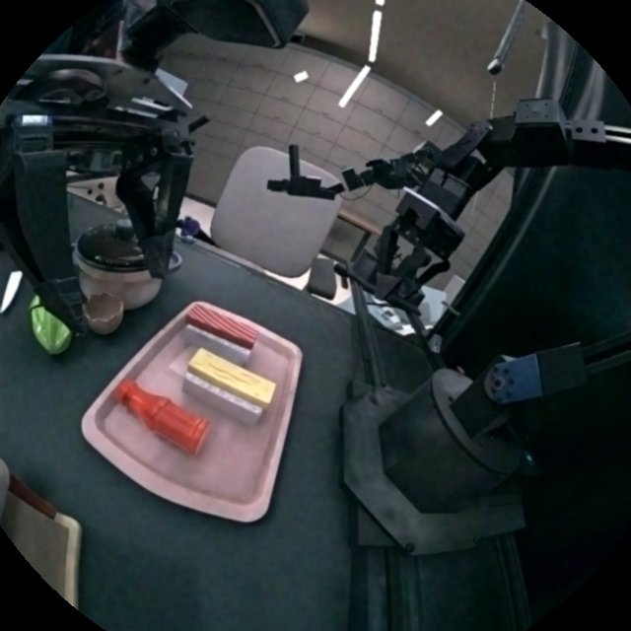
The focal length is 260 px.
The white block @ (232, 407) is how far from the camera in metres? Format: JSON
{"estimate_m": 0.20}
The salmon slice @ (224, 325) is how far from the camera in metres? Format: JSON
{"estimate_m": 0.25}
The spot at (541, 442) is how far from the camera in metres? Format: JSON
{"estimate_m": 0.23}
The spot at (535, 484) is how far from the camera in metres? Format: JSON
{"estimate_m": 0.21}
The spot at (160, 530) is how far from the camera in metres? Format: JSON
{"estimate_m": 0.10}
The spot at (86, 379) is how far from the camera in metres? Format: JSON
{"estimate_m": 0.16}
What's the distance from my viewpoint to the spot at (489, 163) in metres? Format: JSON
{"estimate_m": 0.22}
